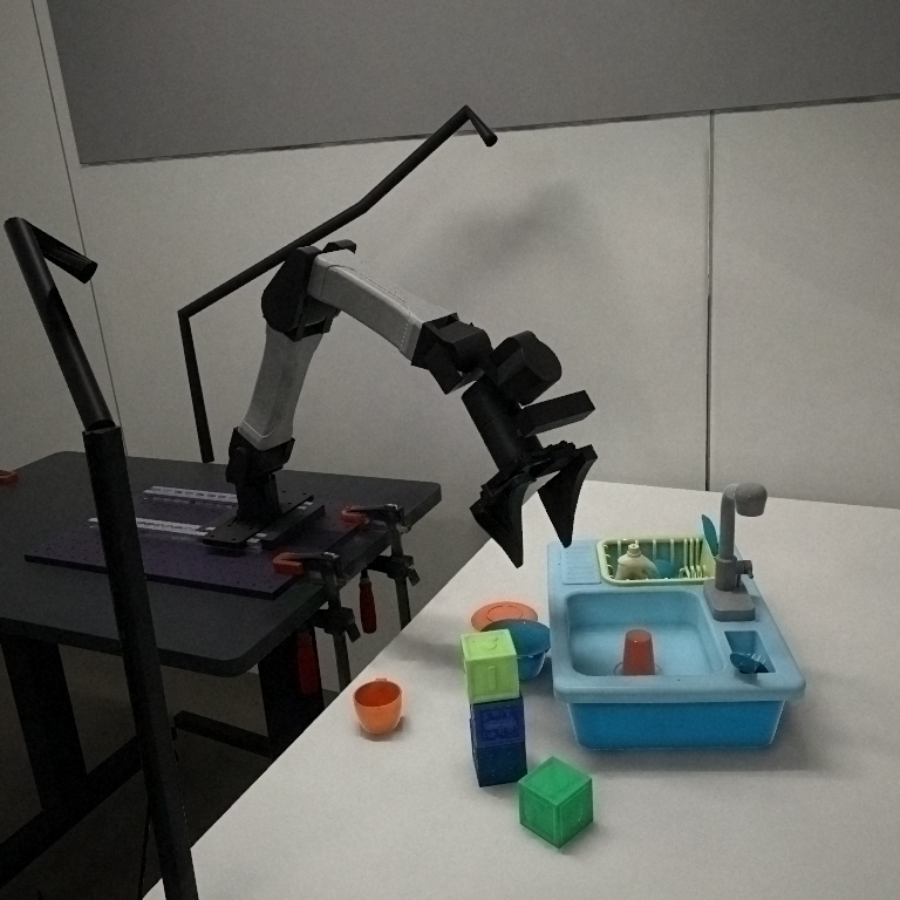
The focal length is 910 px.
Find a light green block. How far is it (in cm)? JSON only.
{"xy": [496, 665], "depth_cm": 94.6}
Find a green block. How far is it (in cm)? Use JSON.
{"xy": [560, 816], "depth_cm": 88.4}
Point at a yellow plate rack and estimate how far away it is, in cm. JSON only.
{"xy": [696, 579], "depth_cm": 117.9}
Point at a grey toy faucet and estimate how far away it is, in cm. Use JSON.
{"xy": [728, 585], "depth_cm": 112.1}
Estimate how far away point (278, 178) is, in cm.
191.3
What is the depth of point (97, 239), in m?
2.191
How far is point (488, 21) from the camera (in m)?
1.611
